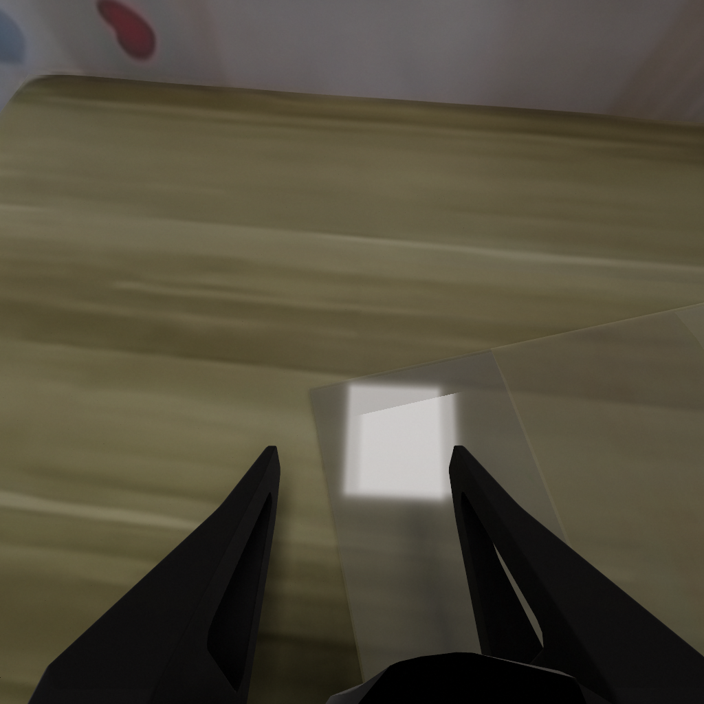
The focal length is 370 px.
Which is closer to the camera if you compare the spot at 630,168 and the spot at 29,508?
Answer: the spot at 29,508
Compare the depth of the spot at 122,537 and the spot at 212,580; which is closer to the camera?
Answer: the spot at 212,580
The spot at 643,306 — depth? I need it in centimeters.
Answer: 20.8cm
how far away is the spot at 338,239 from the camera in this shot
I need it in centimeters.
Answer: 22.6cm
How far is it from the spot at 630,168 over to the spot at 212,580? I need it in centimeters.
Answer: 32.5cm
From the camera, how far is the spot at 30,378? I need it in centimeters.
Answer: 19.3cm
